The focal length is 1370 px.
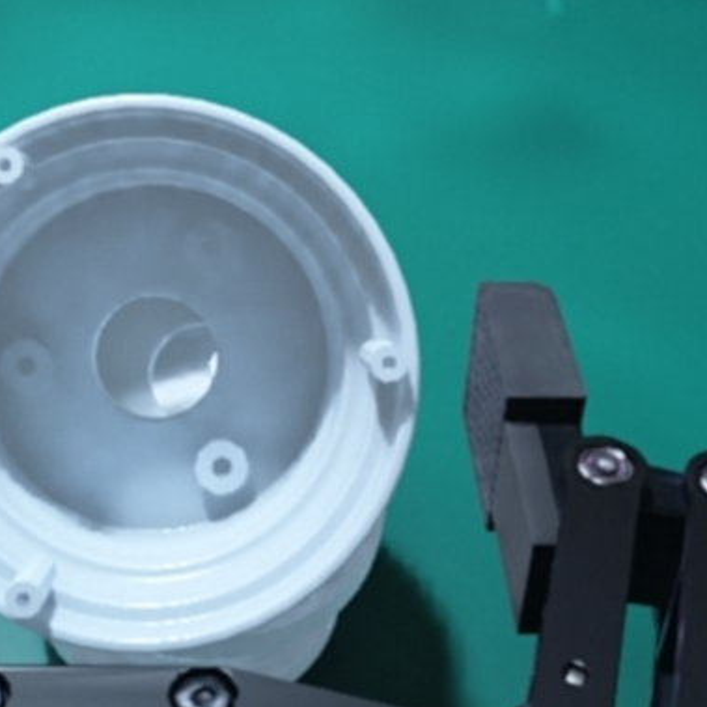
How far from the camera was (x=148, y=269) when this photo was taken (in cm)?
16.8

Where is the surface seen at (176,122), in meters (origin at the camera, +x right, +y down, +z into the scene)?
(-0.020, -0.026, 0.149)

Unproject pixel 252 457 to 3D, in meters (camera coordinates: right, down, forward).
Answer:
(-0.013, 0.013, 0.170)

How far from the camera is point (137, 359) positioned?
198 millimetres

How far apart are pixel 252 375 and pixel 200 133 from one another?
0.112 ft

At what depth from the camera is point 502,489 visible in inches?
5.27

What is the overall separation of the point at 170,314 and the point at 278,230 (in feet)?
0.14

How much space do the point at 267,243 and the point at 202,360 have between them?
0.06 meters

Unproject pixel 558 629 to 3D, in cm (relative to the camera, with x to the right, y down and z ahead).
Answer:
(1.6, 2.1, 11.0)

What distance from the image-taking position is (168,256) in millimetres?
168

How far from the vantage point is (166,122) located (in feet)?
0.49

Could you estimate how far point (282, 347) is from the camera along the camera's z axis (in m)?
0.17

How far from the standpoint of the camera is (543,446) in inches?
5.13

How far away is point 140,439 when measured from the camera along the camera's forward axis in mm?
169

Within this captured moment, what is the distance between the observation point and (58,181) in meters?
0.15
